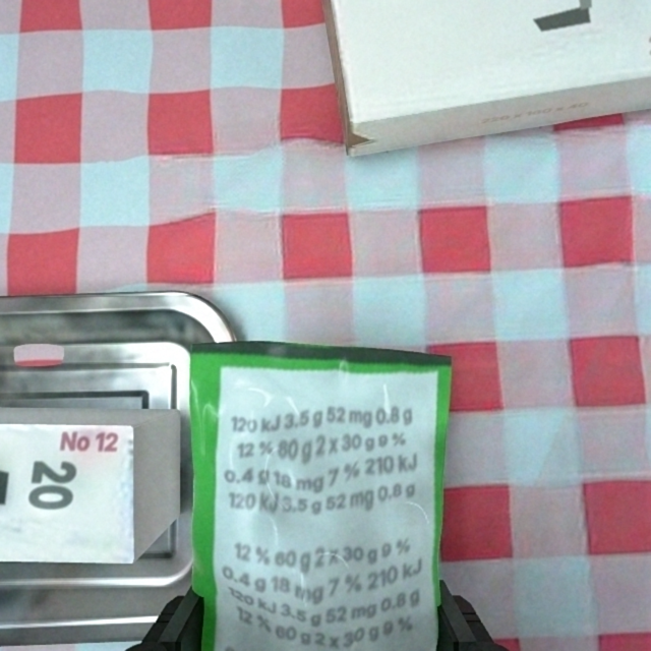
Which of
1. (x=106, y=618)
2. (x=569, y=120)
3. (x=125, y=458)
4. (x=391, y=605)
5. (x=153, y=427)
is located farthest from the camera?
(x=569, y=120)

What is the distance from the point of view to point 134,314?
0.233 meters

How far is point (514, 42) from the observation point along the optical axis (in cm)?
21.9

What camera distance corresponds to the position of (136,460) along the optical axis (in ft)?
0.605

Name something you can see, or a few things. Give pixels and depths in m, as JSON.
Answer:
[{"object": "green snack bag", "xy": [314, 520], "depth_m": 0.136}]

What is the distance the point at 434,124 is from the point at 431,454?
6.86 inches

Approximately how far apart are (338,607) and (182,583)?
144 millimetres

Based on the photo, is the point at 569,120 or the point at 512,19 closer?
the point at 512,19

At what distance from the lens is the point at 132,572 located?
23.5 cm

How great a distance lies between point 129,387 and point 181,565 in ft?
0.333

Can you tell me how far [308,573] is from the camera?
12.9cm

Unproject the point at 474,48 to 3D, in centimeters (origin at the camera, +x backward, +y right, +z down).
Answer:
(-21.9, 7.6, -14.1)

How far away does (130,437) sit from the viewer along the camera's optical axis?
0.182m

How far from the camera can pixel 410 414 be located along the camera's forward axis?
0.497 ft

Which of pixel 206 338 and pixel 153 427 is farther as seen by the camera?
pixel 206 338

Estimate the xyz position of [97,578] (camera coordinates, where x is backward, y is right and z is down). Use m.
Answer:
(-0.235, -0.125, 0.138)

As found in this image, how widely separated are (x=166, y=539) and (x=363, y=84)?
0.861 feet

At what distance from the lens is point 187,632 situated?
0.124 m
